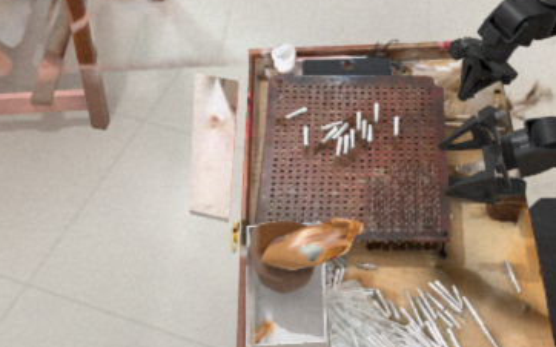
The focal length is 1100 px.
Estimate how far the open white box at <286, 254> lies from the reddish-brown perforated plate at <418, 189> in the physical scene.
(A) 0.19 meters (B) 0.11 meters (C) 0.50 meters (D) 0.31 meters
(D)
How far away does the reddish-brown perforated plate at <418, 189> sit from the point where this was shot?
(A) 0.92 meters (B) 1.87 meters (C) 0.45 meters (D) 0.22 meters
(B)
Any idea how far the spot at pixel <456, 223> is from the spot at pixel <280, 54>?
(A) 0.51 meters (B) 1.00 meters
(A)
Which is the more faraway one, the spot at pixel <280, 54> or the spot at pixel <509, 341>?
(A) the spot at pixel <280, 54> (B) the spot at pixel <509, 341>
(A)
